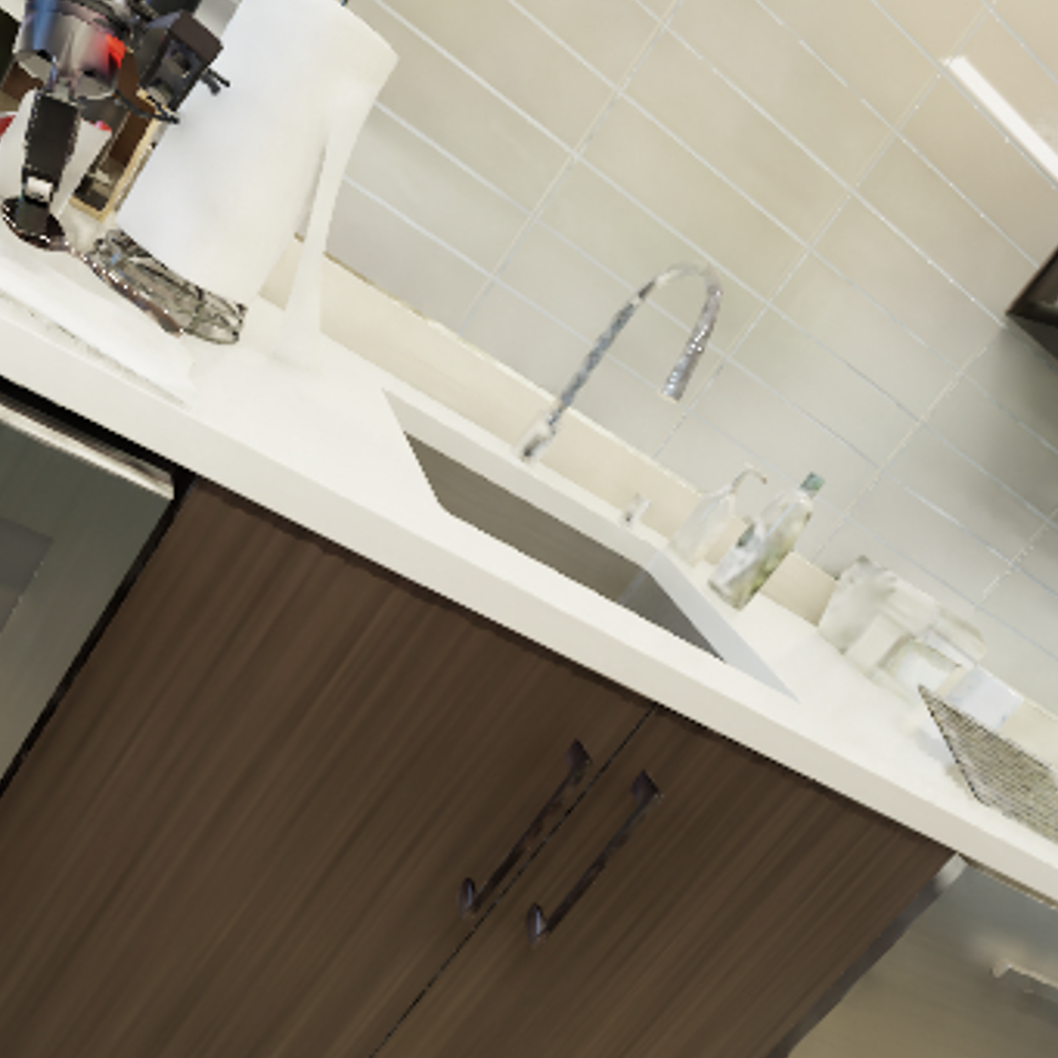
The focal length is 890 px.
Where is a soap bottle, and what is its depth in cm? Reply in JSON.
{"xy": [767, 538], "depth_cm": 128.5}
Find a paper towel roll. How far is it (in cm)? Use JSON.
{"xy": [234, 218], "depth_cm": 82.4}
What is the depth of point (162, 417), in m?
0.661
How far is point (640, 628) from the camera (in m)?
0.900
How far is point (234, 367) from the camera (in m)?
0.846
